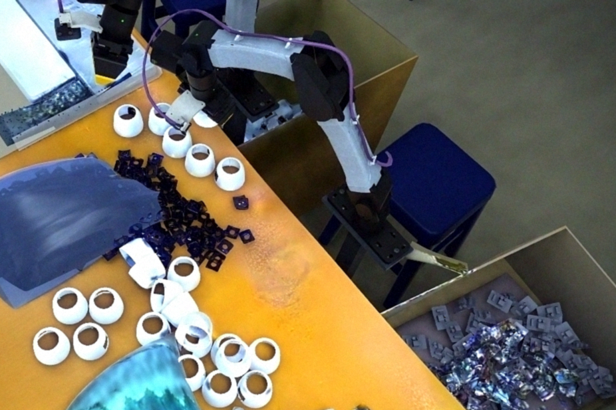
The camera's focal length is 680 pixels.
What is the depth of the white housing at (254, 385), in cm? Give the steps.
Real size ≈ 7.1 cm
Edges: (254, 370), (254, 407)
Size in pixels = 407 - 370 = 37 px
Depth = focal length · real size / size in pixels = 680 · 7.1 / 37 = 130.5 cm
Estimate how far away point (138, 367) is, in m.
1.19
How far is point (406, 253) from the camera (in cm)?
143.6
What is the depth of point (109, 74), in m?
1.19
